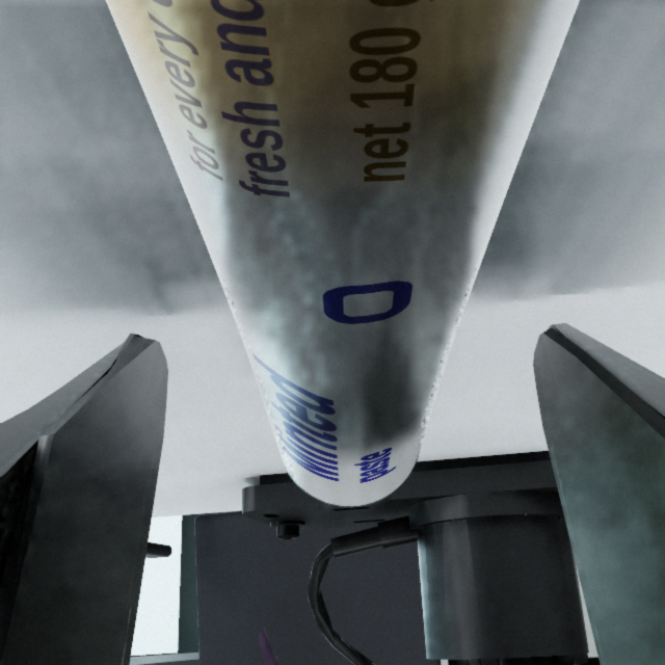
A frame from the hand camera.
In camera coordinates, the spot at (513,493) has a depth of 11.5 inches.
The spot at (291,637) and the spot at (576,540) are 51.4 inches apart.
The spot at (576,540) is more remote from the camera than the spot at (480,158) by 2.5 inches.
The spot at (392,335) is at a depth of 3.6 inches.
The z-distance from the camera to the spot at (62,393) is 4.5 inches.
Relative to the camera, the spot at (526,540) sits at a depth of 11.4 inches.
